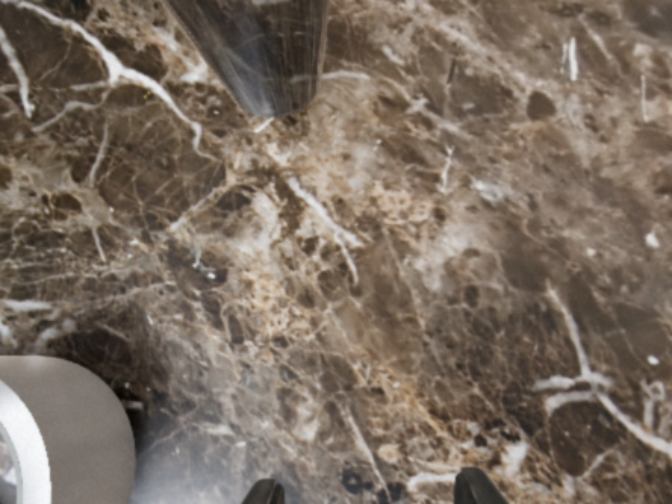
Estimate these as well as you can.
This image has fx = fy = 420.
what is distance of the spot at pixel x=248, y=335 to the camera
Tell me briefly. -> 18.7 centimetres from the camera.
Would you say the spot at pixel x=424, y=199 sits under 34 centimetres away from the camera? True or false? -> True.
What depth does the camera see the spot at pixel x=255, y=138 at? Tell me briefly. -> About 21.2 centimetres.
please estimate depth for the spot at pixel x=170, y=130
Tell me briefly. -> About 21.4 centimetres from the camera.
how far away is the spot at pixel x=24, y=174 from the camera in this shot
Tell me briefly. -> Depth: 21.1 centimetres.
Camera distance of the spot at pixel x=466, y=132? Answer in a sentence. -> Its depth is about 20.9 centimetres.
